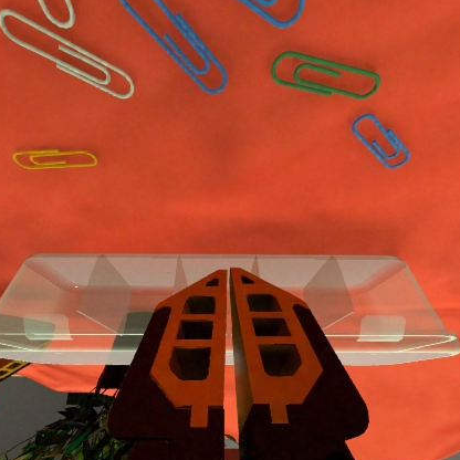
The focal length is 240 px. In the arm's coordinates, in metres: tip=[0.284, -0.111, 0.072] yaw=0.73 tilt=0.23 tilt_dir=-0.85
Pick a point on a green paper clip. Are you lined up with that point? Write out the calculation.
Green paper clip: at (325, 62)
Going straight down, the gripper lands at: (228, 217)
Offset right in the image ≈ 0.026 m
Offset up in the image ≈ 0.079 m
Image right, in the arm's axes = (cos(yaw), sin(yaw)) = (cos(0.73), sin(0.73)) = (0.745, 0.667)
Image up, in the arm's axes = (-sin(yaw), cos(yaw)) = (-0.667, 0.745)
Move = offset right × image right + offset up × image up = 0.026 × (0.745, 0.667) + 0.079 × (-0.667, 0.745) = (-0.033, 0.076) m
New position = tip + move = (0.284, -0.111) + (-0.033, 0.076) = (0.251, -0.035) m
Length of the move = √((-0.033)² + 0.076²) = 0.083 m
Lined up (within 0.02 m)? 0.083 ≥ 0.02, so no
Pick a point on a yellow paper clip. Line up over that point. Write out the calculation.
Yellow paper clip: at (58, 166)
Going straight down, the gripper lands at: (228, 217)
Offset right in the image ≈ -0.074 m
Offset up in the image ≈ 0.039 m
Image right, in the arm's axes = (cos(yaw), sin(yaw)) = (cos(0.73), sin(0.73)) = (0.745, 0.667)
Image up, in the arm's axes = (-sin(yaw), cos(yaw)) = (-0.667, 0.745)
Move = offset right × image right + offset up × image up = -0.074 × (0.745, 0.667) + 0.039 × (-0.667, 0.745) = (-0.081, -0.020) m
New position = tip + move = (0.284, -0.111) + (-0.081, -0.020) = (0.203, -0.131) m
Length of the move = √((-0.081)² + (-0.020)²) = 0.083 m
Lined up to begin with (within 0.02 m)? 0.083 ≥ 0.02, so no
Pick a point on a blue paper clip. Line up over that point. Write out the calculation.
Blue paper clip: at (378, 125)
Going straight down, the gripper lands at: (228, 217)
Offset right in the image ≈ 0.052 m
Offset up in the image ≈ 0.058 m
Image right, in the arm's axes = (cos(yaw), sin(yaw)) = (cos(0.73), sin(0.73)) = (0.745, 0.667)
Image up, in the arm's axes = (-sin(yaw), cos(yaw)) = (-0.667, 0.745)
Move = offset right × image right + offset up × image up = 0.052 × (0.745, 0.667) + 0.058 × (-0.667, 0.745) = (0.000, 0.078) m
New position = tip + move = (0.284, -0.111) + (0.000, 0.078) = (0.284, -0.033) m
Length of the move = √(0.000² + 0.078²) = 0.078 m
Lined up to begin with (within 0.02 m)? 0.078 ≥ 0.02, so no
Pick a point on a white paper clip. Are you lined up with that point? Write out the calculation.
White paper clip: at (73, 53)
Going straight down, the gripper lands at: (228, 217)
Offset right in the image ≈ -0.046 m
Offset up in the image ≈ 0.080 m
Image right, in the arm's axes = (cos(yaw), sin(yaw)) = (cos(0.73), sin(0.73)) = (0.745, 0.667)
Image up, in the arm's axes = (-sin(yaw), cos(yaw)) = (-0.667, 0.745)
Move = offset right × image right + offset up × image up = -0.046 × (0.745, 0.667) + 0.080 × (-0.667, 0.745) = (-0.088, 0.029) m
New position = tip + move = (0.284, -0.111) + (-0.088, 0.029) = (0.196, -0.082) m
Length of the move = √((-0.088)² + 0.029²) = 0.093 m
Lined up (within 0.02 m)? 0.093 ≥ 0.02, so no
